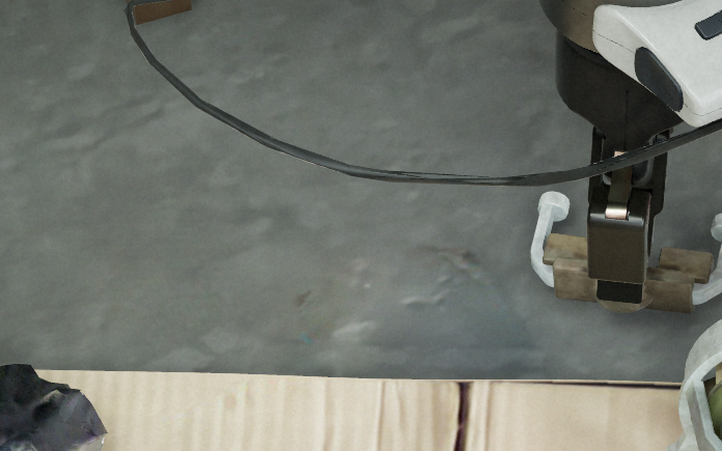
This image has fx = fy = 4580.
**From the camera, how far is the cloth rag at <11, 429> (m)? No need to be exact.**
Looks like 2.1 meters.

**Now find how far pixel <568, 3> is from the motor bracket at <551, 253>. [m] No need to be exact.**
Looks like 0.2 meters.

**What's the range from the camera to pixel <623, 6> (m)? No need to be exact.**
Roughly 2.0 meters from the viewpoint.

**Say whether the motor bracket at <551, 253> is located less than 3.4 meters from the camera that shot this.**
Yes.

